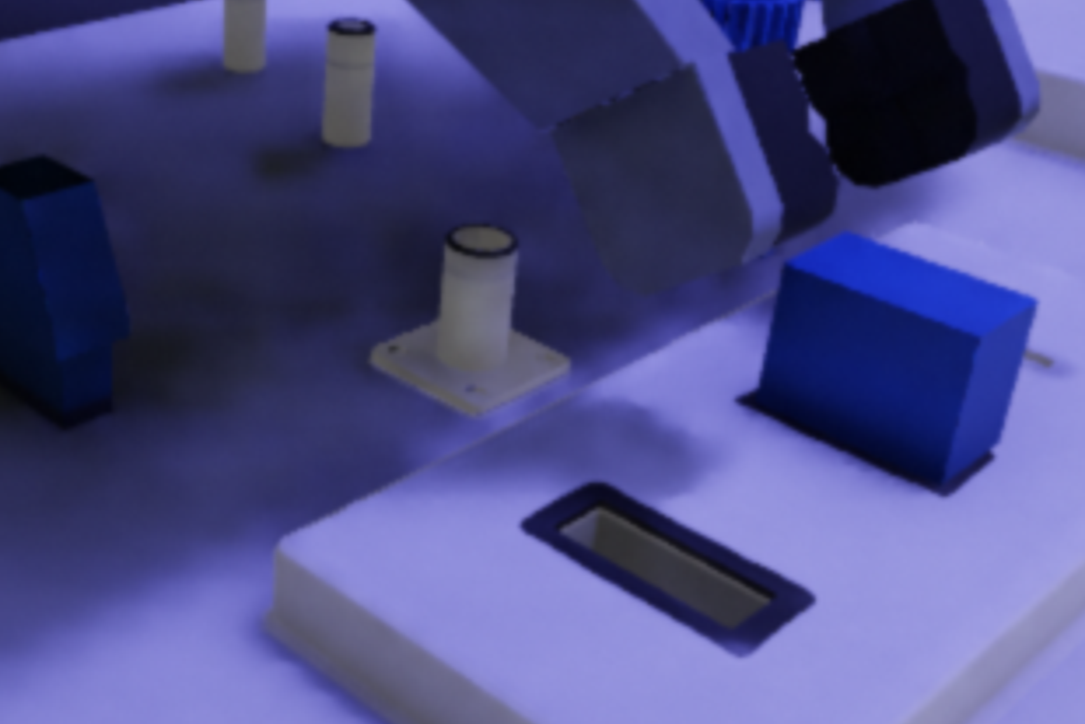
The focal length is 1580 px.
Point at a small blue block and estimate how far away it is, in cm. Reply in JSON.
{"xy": [50, 274], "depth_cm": 16.5}
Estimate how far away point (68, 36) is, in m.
0.298
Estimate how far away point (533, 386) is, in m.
0.184
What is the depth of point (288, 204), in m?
0.231
